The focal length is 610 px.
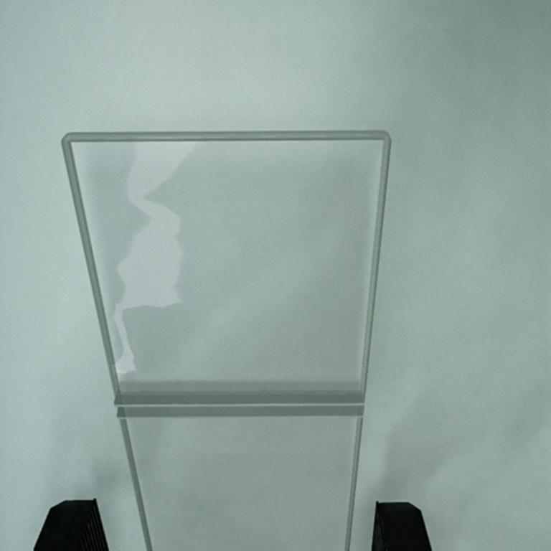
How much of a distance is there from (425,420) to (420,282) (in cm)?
3.4

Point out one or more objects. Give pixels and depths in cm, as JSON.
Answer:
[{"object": "long clear divider", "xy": [257, 295], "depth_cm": 10.7}]

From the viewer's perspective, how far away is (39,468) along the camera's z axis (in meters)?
0.136

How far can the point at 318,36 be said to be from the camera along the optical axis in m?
0.089

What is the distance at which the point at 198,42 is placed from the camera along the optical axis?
0.294 feet

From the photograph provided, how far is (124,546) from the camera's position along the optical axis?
150 millimetres

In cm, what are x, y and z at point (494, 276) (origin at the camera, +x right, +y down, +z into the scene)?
(3.9, 0.0, 11.0)

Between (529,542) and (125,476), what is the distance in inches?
3.86

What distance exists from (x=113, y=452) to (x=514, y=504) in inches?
3.63

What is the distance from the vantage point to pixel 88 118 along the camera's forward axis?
0.095 m

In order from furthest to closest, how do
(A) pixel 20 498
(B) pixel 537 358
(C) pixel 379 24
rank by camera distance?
(A) pixel 20 498
(B) pixel 537 358
(C) pixel 379 24

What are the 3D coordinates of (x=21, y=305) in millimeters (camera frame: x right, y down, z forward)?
(-47, 6, 113)

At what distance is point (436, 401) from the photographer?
126mm

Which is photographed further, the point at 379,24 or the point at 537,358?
the point at 537,358

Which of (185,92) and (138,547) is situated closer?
(185,92)

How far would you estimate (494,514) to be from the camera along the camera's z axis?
0.472ft

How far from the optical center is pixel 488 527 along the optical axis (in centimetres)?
14.6

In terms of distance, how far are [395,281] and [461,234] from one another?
0.014 m
